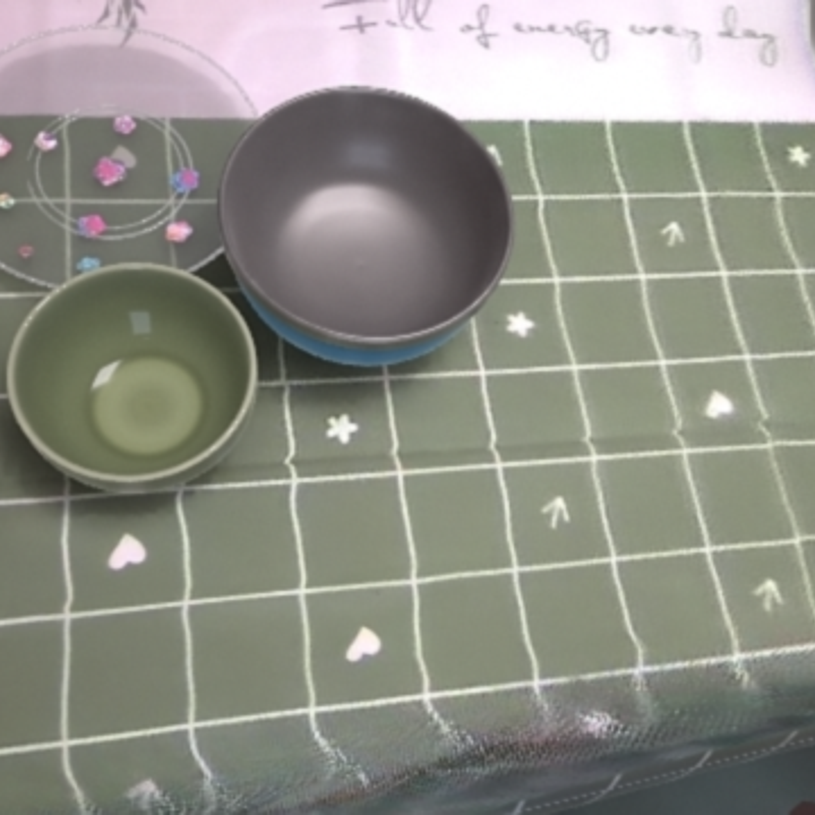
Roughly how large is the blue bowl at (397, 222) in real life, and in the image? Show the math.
Actual span ≈ 12.5 cm
Opposite edges: (304, 95), (431, 350)
Span in pixels = √((431 - 304)² + (350 - 95)²) = 285 px
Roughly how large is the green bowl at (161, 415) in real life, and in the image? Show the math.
Actual span ≈ 9.3 cm
Opposite edges: (6, 378), (258, 378)
Span in pixels = 258 - 6 = 252 px
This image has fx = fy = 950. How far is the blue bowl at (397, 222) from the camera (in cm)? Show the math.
Depth = focal length × actual span / span in pixels = 950 × 12.5 / 285 = 41.7 cm
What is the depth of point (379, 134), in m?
0.435
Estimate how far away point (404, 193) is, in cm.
44.9
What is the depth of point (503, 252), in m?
0.399
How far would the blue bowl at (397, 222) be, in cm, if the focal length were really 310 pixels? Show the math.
Depth = focal length × actual span / span in pixels = 310 × 12.5 / 285 = 13.6 cm
